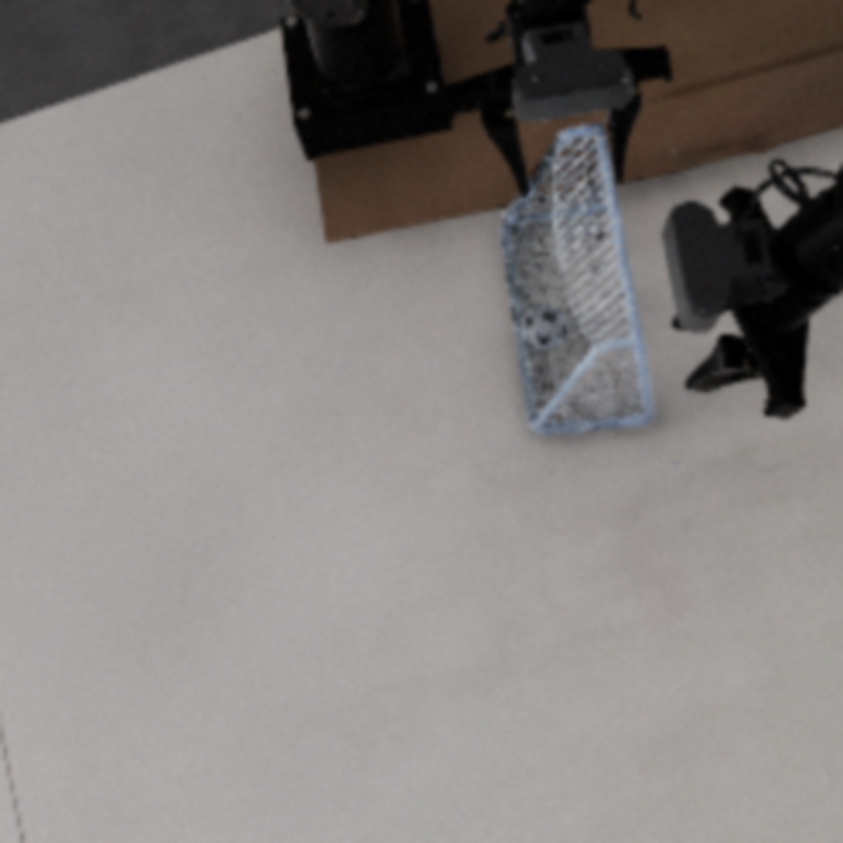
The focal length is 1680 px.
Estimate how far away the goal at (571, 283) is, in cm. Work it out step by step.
Actual span ≈ 21.0 cm
Edge pixels: (551, 147), (593, 429)
Apparent span = √((593 - 551)² + (429 - 147)²) = 285 px
Depth = focal length × actual span / apparent span = 1680 × 21.0 / 285 = 123.8 cm
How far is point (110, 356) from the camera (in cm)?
132.7
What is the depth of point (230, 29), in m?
2.426
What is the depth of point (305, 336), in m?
1.314
